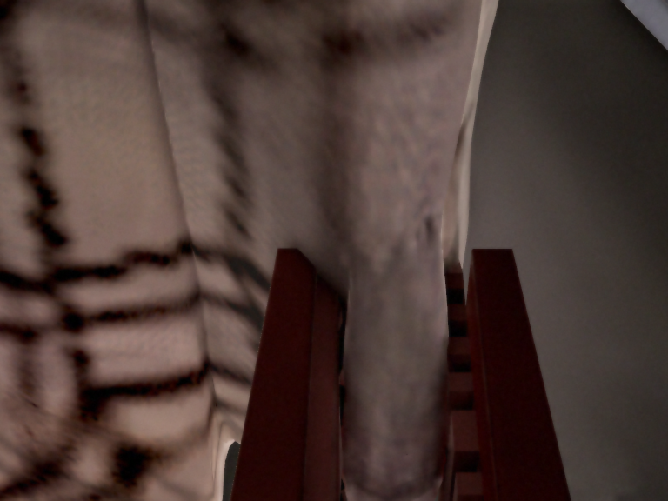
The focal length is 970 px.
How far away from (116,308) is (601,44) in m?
0.072

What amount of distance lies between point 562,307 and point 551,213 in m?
0.021

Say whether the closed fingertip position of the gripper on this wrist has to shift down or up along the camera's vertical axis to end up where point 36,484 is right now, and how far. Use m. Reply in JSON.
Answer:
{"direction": "down", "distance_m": 0.025}

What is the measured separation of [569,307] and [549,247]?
15 mm

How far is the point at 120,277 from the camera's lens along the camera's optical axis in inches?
4.78

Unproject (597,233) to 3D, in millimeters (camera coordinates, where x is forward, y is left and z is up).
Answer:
(148, -41, 3)

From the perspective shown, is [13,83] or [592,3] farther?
[592,3]

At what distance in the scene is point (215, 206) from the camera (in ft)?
0.344

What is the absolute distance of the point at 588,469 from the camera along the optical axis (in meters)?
0.191

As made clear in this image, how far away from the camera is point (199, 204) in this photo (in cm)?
10.7

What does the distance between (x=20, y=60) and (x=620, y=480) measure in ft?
0.480

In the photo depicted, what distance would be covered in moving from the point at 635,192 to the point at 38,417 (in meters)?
0.091

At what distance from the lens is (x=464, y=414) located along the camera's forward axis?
8.0cm

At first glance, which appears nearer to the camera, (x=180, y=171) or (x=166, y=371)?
(x=180, y=171)

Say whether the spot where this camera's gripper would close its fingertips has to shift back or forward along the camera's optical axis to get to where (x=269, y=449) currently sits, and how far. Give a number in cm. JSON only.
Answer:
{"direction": "back", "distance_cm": 2.3}

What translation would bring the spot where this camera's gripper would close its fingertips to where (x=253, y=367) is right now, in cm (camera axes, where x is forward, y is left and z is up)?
(2.1, 1.6, -0.6)

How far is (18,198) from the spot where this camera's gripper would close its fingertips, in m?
0.046

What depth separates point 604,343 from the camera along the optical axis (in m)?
0.166

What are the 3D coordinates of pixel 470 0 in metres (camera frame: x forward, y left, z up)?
(0.078, -0.011, 0.020)

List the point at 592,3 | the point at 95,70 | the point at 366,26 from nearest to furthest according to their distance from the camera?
the point at 366,26 → the point at 95,70 → the point at 592,3

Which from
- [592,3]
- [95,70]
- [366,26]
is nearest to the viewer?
[366,26]

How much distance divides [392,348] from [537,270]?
7.9 centimetres

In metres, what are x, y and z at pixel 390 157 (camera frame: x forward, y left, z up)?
(0.081, -0.005, 0.008)

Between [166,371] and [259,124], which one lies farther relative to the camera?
[166,371]

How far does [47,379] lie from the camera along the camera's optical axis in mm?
133

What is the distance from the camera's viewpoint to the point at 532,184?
142 mm

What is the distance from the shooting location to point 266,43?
8.3 centimetres
